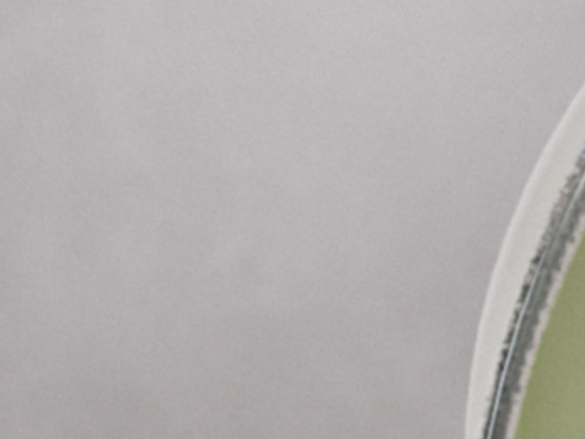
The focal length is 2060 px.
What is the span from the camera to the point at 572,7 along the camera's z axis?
0.30 metres

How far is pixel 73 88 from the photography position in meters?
0.28

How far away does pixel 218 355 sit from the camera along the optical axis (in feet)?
0.97

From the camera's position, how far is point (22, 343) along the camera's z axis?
283 millimetres

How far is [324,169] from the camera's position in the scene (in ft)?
0.96

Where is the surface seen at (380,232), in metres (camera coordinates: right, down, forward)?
(0.013, 0.002, 0.300)

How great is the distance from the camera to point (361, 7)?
11.37 inches

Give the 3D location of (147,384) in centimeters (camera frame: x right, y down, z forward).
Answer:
(-2.0, 2.3, 29.2)

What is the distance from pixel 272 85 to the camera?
28.7cm

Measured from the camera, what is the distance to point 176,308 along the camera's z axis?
0.952 ft

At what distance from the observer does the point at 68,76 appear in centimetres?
27.5
